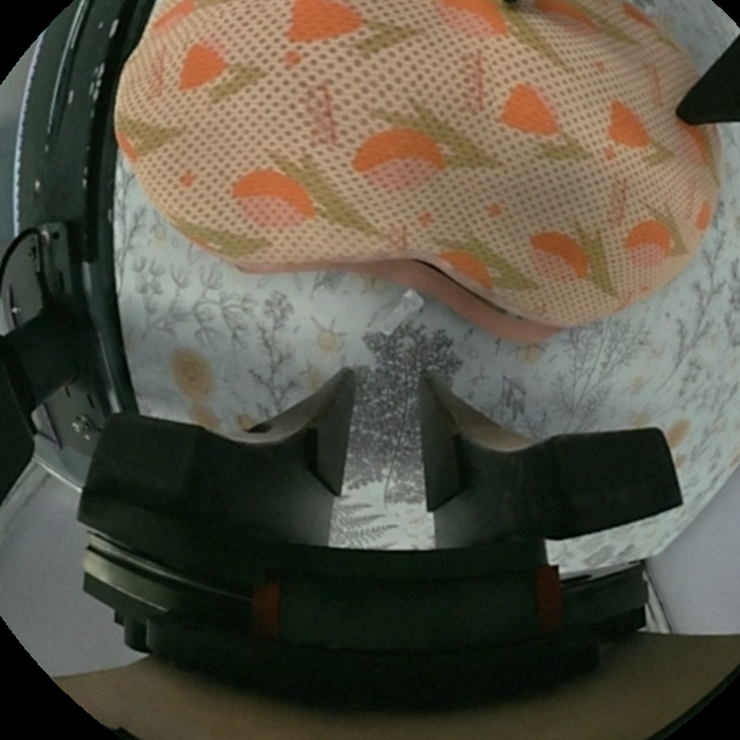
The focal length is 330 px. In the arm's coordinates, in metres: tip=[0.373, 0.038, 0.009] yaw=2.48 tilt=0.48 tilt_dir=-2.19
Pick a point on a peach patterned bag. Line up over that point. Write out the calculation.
Peach patterned bag: at (340, 126)
Spot straight below the gripper: (388, 329)
Offset right in the picture ≈ -0.016 m
Offset up in the picture ≈ 0.095 m
Picture right, in the arm's axes = (cos(yaw), sin(yaw)) = (cos(2.48), sin(2.48)) = (-0.789, 0.614)
Picture up, in the arm's axes = (-sin(yaw), cos(yaw)) = (-0.614, -0.789)
Move = offset right · picture right + offset up · picture up = -0.016 · (-0.789, 0.614) + 0.095 · (-0.614, -0.789) = (-0.046, -0.085) m
Target = tip + move = (0.373, 0.038) + (-0.046, -0.085) = (0.327, -0.047) m
Distance to move = √((-0.046)² + (-0.085)²) = 0.097 m
Lined up before the move (within 0.02 m)? 0.097 ≥ 0.02, so no
